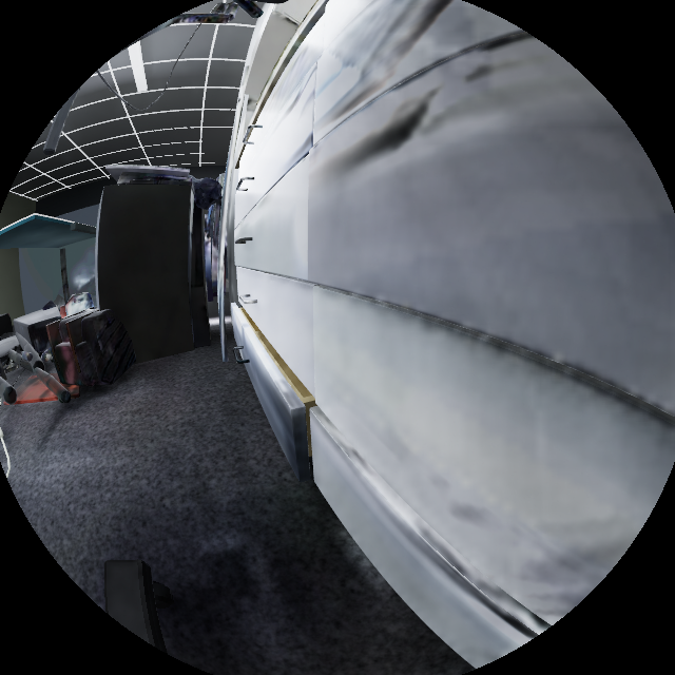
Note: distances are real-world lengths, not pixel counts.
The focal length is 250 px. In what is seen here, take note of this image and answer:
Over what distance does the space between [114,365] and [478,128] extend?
1.191 metres

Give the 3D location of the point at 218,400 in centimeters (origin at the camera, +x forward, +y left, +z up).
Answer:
(71.4, 38.0, -20.1)

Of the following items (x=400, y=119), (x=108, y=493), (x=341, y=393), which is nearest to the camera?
(x=400, y=119)

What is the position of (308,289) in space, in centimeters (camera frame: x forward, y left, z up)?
(26.6, 3.2, 5.2)

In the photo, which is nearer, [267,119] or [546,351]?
[546,351]

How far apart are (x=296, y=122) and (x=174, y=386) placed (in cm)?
89.2

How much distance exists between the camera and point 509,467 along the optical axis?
8.3 cm

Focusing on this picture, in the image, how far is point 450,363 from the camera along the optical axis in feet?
0.369

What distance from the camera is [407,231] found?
0.115 meters

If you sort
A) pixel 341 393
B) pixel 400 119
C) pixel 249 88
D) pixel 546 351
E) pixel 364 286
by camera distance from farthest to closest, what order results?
pixel 249 88 > pixel 341 393 > pixel 364 286 > pixel 400 119 > pixel 546 351

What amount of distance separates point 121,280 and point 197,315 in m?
0.436

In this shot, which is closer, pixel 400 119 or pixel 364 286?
pixel 400 119

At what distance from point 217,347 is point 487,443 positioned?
4.138 feet

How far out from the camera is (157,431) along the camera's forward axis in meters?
0.525

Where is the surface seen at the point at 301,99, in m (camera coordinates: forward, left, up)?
(0.205, 0.045, 0.296)

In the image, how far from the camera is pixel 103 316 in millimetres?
663

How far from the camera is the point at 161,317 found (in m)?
0.917

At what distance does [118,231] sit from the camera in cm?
62.2

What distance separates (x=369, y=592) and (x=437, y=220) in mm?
440

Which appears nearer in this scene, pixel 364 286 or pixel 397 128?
pixel 397 128

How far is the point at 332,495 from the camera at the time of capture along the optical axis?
0.271 m

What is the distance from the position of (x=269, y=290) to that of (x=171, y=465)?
0.460 m

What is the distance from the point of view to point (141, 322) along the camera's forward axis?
85.7 cm
